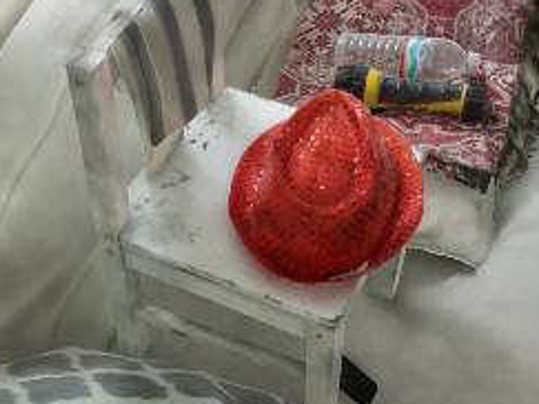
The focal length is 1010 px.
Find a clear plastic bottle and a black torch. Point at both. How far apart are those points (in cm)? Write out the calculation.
Clear plastic bottle: pixel (442, 56), depth ≈ 137.0 cm
Black torch: pixel (347, 76), depth ≈ 138.0 cm
Difference in the image plane ≈ 13.0 cm
Depth difference = 138.0 - 137.0 = 1.0 cm
Straight-line distance = sqrt(difference in the image plane^2 + depth difference^2) = sqrt(13.0^2 + 1.0^2) = 13.0 cm
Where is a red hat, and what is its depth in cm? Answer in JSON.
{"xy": [287, 192], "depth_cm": 102.2}
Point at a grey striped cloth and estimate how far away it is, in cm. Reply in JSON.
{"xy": [169, 23], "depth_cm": 100.4}
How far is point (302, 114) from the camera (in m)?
1.07
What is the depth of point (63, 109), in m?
1.19
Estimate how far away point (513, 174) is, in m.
1.35
